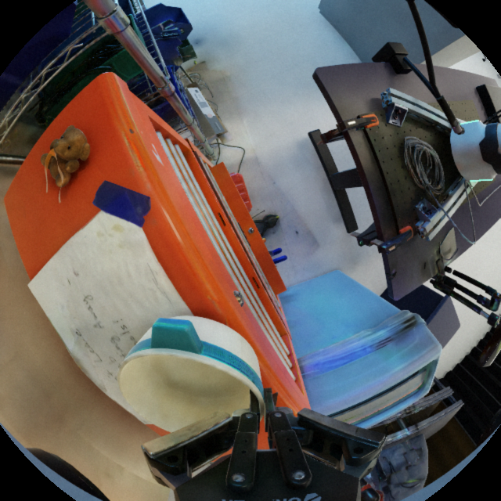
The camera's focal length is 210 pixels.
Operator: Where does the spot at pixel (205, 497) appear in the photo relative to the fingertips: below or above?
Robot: Below
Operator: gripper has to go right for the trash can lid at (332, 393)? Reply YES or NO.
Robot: YES
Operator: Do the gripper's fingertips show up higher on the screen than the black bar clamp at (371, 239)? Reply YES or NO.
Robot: NO
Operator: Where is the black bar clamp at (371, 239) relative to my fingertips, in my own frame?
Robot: Right: 27.9 cm, up: 18.7 cm, forward: 27.2 cm
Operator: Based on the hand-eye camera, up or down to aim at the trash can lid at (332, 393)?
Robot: Down
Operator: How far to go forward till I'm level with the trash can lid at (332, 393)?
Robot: 31.0 cm
